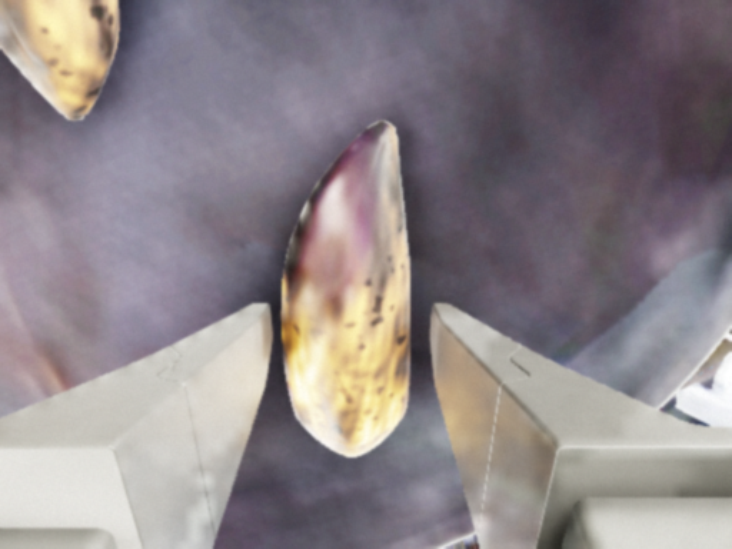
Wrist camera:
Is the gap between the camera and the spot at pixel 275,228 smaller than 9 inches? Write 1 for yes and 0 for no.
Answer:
1
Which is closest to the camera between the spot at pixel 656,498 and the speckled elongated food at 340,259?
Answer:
The spot at pixel 656,498.
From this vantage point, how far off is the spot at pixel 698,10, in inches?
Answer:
5 inches.
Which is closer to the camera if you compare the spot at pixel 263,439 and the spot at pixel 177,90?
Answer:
The spot at pixel 177,90.
